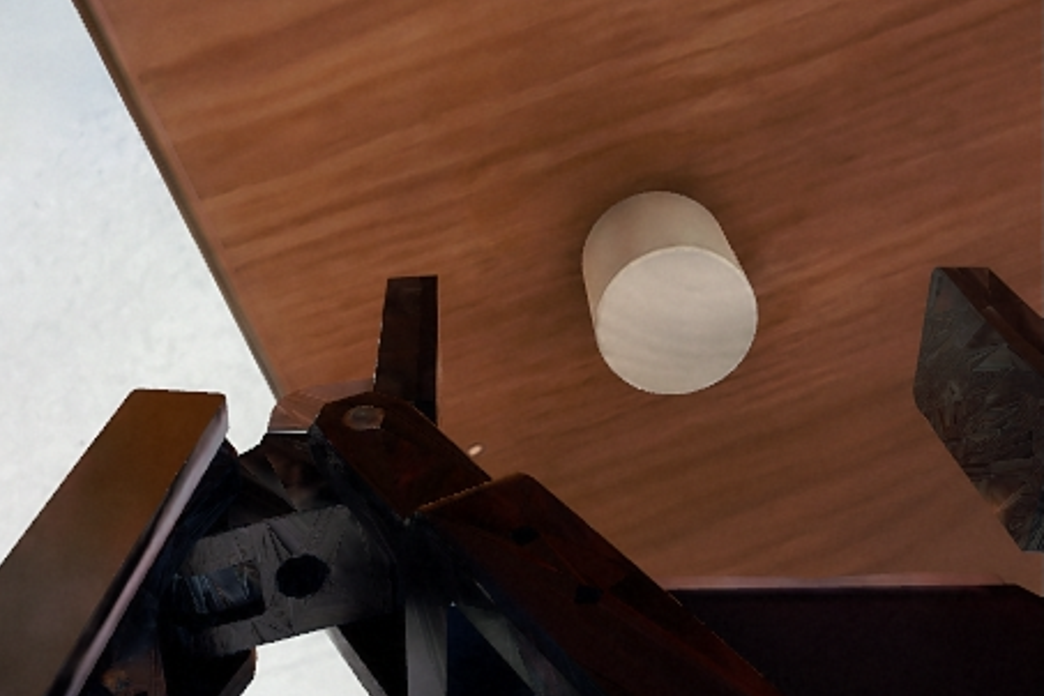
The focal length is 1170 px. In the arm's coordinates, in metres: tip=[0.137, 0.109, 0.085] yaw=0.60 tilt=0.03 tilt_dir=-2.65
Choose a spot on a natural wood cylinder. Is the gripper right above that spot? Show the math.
Natural wood cylinder: pixel (704, 312)
Where the gripper would land: (624, 178)
Gap right in the image ≈ 0.012 m
Gap up in the image ≈ -0.014 m
Image right, in the arm's axes = (cos(yaw), sin(yaw)) = (cos(0.60), sin(0.60)) = (0.825, 0.565)
Image up, in the arm's axes = (-sin(yaw), cos(yaw)) = (-0.565, 0.825)
Move = gap right × image right + gap up × image up = 0.012 × (0.825, 0.565) + (-0.014) × (-0.565, 0.825) = (0.018, -0.005) m
New position = tip + move = (0.137, 0.109) + (0.018, -0.005) = (0.155, 0.104) m
Length of the move = √(0.018² + (-0.005)²) = 0.019 m
Lined up (within 0.02 m)? 0.019 < 0.02, so yes
